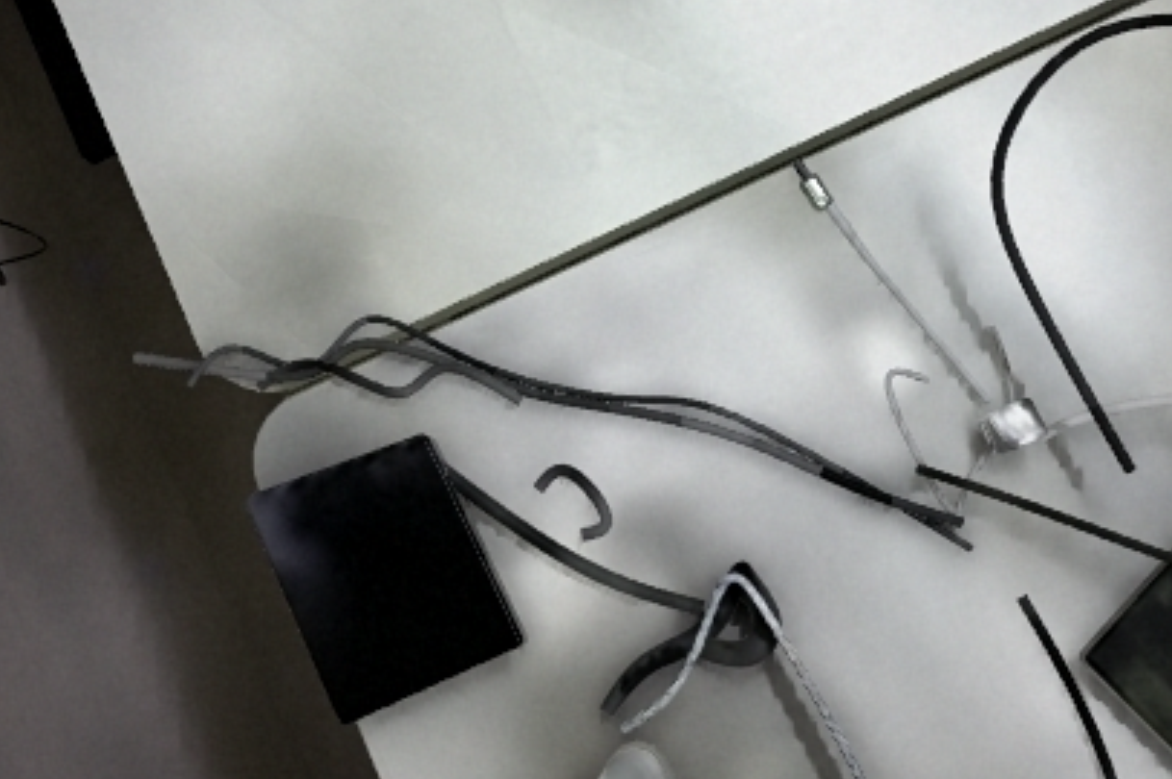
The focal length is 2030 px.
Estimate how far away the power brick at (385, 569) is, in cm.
97.7
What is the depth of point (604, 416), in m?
1.014
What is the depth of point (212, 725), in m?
1.725
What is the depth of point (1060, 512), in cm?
94.3
